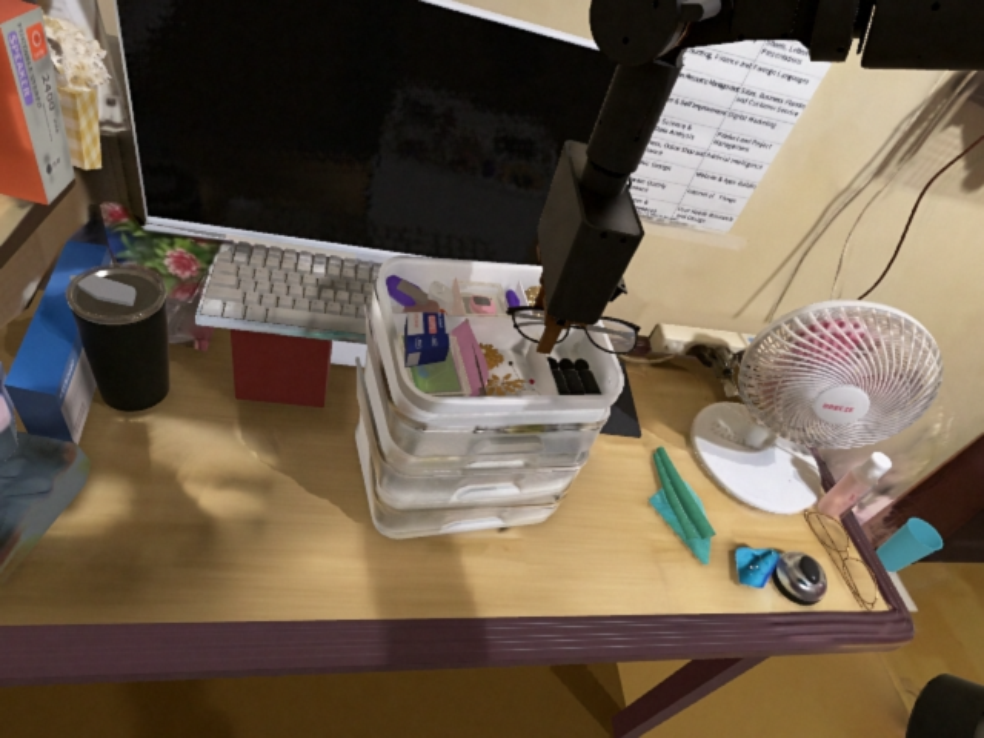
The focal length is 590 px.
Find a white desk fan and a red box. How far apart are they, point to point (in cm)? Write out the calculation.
White desk fan: at (831, 342), depth ≈ 74.4 cm
Red box: at (265, 352), depth ≈ 72.4 cm
Gap in the image plane ≈ 70.6 cm
Depth gap = 74.4 - 72.4 = 2.0 cm
Total distance = sqrt(gap in the image plane^2 + depth gap^2) = sqrt(70.6^2 + 2.0^2) = 70.6 cm
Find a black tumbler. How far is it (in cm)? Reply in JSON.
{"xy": [120, 371], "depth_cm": 66.6}
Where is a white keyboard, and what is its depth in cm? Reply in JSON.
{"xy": [257, 277], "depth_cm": 72.2}
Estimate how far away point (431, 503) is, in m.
0.670
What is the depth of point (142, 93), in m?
0.574
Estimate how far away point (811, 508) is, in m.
0.893
